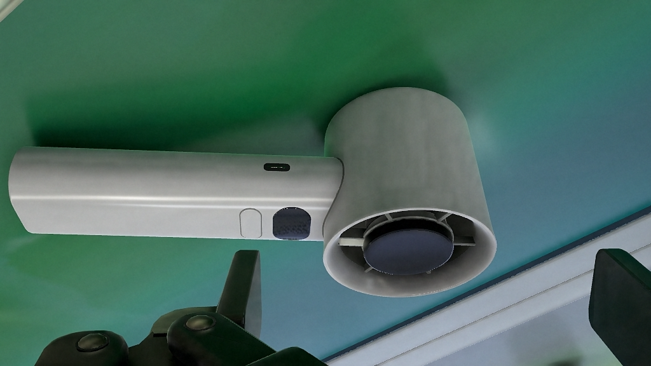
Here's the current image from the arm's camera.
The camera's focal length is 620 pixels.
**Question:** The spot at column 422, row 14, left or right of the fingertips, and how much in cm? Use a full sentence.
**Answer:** The horizontal offset in the image from the tool tip to the spot at column 422, row 14 is 0.6 cm right.

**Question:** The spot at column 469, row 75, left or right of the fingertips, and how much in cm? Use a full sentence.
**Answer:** The horizontal offset in the image from the tool tip to the spot at column 469, row 75 is 2.7 cm right.

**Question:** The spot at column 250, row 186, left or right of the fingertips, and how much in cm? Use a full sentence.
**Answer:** The horizontal offset in the image from the tool tip to the spot at column 250, row 186 is 5.0 cm left.

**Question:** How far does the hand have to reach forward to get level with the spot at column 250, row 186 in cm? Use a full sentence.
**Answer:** Moving straight along its axis, the tool tip reaches the level of the spot at column 250, row 186 after 3.4 cm.

